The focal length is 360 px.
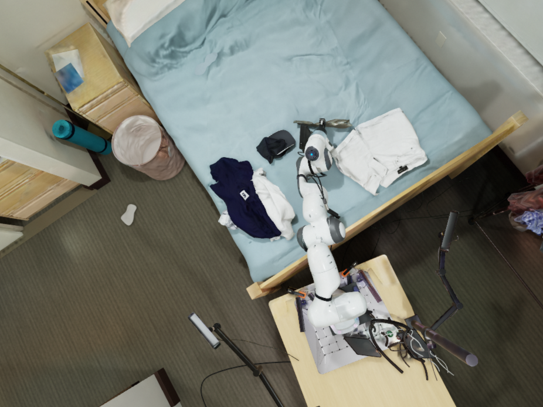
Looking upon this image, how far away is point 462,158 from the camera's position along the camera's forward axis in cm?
179.8

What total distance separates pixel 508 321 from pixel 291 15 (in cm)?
250.1

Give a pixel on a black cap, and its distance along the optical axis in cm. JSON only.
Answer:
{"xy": [281, 145], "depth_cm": 205.9}

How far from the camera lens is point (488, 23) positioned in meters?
2.068

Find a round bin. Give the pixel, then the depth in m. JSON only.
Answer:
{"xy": [163, 160], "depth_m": 2.733}

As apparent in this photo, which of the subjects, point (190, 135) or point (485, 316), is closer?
point (190, 135)

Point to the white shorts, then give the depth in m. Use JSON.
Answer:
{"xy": [366, 148], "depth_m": 1.997}

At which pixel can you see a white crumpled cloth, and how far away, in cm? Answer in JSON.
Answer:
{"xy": [280, 206], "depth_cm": 189.3}

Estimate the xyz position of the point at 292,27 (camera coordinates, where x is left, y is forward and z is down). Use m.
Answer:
(-0.131, 2.210, -1.076)

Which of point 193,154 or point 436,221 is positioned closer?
point 193,154

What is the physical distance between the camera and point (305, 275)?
8.989 ft

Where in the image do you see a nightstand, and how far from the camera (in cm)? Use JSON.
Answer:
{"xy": [113, 94], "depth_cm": 251.9}

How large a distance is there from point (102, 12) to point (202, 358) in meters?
2.492

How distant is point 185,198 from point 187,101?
96.6cm

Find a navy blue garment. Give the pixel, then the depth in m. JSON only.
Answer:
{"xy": [253, 217], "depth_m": 1.931}

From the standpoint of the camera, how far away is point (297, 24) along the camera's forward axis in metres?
2.210

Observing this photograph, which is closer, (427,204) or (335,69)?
(335,69)

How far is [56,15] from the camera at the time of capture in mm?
2475

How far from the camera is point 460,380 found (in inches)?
96.90

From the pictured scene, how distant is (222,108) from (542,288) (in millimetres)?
2483

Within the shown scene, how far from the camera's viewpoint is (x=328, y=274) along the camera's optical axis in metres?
1.478

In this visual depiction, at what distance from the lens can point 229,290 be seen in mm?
2806

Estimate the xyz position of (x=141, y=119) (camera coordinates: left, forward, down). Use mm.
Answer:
(967, 2727, -620)
